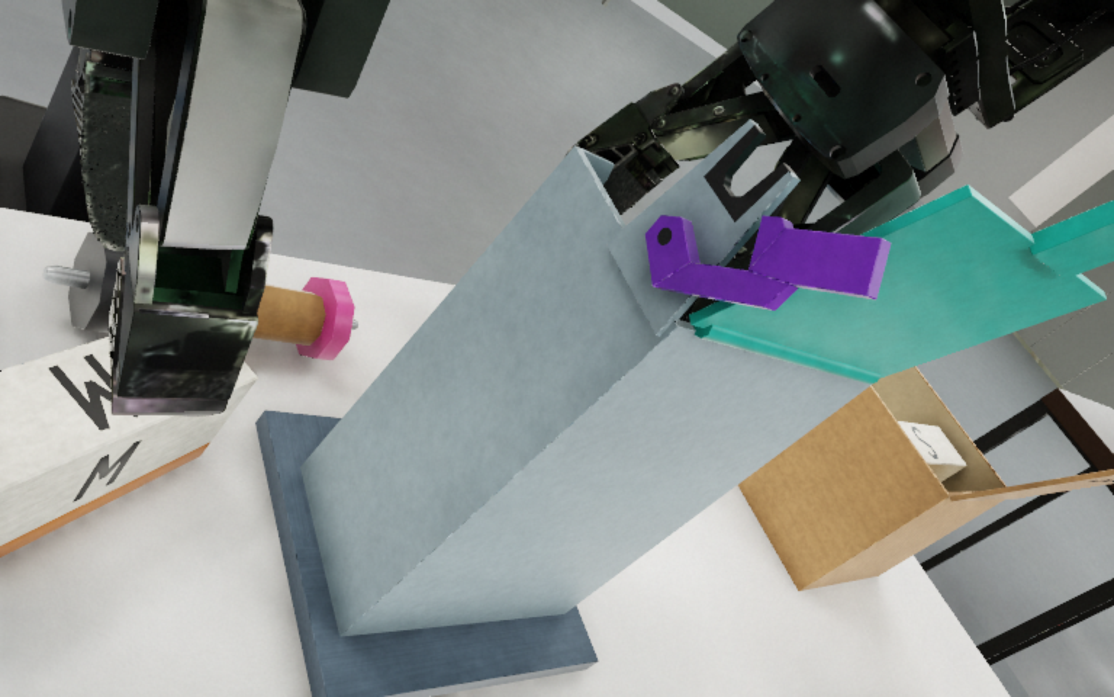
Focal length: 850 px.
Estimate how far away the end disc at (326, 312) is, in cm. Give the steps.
Actual span: about 4.8 cm
Opposite edges: (322, 359), (330, 278)
Apparent span = sqrt((330 - 322)^2 + (359 - 278)^2) = 81 px
Depth = focal length * actual span / apparent span = 850 * 4.8 / 81 = 50.4 cm
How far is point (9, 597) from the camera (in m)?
0.33
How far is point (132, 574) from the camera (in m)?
0.36
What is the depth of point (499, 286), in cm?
34.8
